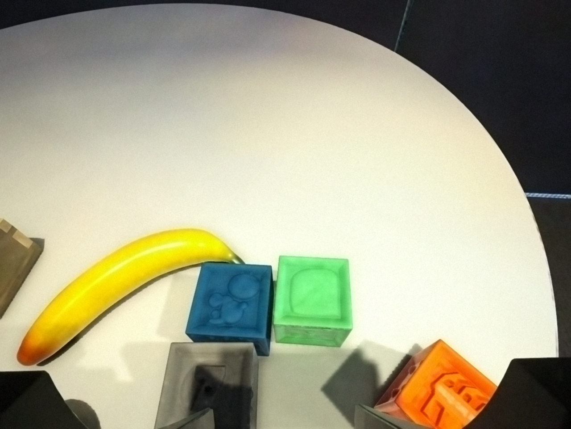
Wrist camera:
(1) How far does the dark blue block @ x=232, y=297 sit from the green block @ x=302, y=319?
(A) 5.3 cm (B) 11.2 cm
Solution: A
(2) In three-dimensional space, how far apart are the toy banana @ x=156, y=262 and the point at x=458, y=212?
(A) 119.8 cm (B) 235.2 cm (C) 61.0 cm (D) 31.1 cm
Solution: D
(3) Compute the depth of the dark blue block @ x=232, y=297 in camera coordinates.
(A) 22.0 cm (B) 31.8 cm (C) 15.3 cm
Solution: A
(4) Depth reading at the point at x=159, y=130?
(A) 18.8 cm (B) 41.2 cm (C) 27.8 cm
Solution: B
